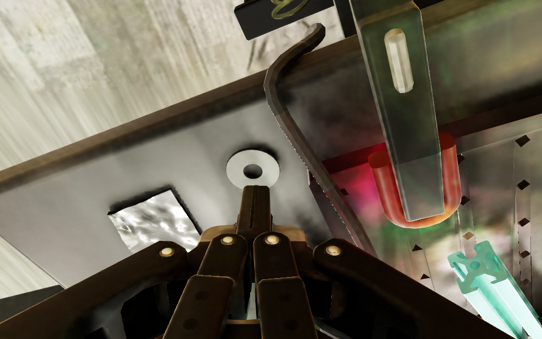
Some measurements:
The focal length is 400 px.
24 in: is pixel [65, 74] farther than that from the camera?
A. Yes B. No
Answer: A.
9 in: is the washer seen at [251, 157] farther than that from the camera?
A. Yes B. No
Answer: B.
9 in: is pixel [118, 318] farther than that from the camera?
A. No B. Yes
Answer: A.
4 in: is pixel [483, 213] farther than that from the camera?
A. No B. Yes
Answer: B.
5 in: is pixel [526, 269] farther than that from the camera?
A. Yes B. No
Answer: A.
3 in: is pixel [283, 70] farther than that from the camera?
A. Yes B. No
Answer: A.
